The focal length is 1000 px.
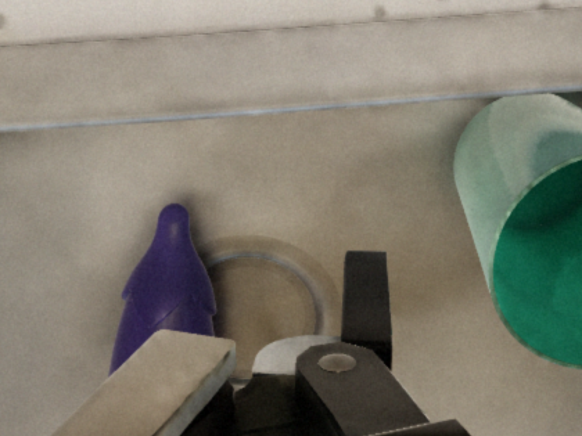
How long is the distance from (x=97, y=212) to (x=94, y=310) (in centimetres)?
2.9

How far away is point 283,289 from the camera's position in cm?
27.4

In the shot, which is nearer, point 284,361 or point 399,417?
point 399,417

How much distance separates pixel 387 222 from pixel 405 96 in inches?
3.49

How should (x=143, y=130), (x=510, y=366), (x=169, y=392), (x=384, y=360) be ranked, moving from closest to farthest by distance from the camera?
(x=169, y=392)
(x=384, y=360)
(x=143, y=130)
(x=510, y=366)

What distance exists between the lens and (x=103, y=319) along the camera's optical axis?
0.273 metres

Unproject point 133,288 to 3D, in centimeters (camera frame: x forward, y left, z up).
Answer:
(25.1, 3.9, -1.8)

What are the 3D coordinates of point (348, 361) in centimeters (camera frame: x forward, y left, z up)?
(12.1, -0.7, -1.7)

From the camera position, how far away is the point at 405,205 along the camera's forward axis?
0.863 feet

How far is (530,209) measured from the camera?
26.2cm

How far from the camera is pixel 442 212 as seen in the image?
26.4 cm

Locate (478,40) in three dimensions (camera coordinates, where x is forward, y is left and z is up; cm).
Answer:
(17.7, -3.4, 3.2)

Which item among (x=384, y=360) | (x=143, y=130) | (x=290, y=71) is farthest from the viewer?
(x=143, y=130)

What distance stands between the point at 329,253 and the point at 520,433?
8.0 cm

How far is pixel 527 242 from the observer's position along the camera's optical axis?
257mm

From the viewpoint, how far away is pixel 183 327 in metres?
0.250

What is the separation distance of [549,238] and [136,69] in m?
0.128

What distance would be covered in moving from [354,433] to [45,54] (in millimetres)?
100

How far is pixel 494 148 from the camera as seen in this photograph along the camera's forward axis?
0.728 feet

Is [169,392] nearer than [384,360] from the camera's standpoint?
Yes

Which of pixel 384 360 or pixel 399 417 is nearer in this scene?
pixel 399 417

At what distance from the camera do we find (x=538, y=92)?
0.180m

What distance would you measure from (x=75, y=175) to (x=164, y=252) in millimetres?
31
